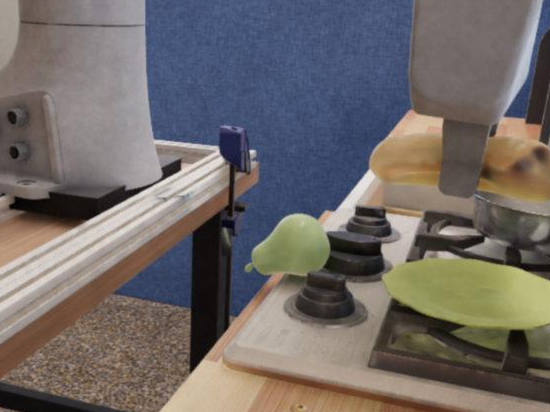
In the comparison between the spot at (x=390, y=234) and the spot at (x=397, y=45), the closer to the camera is the spot at (x=390, y=234).
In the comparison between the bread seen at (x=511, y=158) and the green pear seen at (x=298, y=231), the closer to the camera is the bread.
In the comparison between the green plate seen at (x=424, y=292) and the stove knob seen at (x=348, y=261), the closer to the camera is the green plate.
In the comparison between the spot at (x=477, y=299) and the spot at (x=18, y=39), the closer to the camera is the spot at (x=477, y=299).
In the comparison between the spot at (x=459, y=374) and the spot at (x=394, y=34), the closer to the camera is the spot at (x=459, y=374).
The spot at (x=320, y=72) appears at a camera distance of 139.1 centimeters.
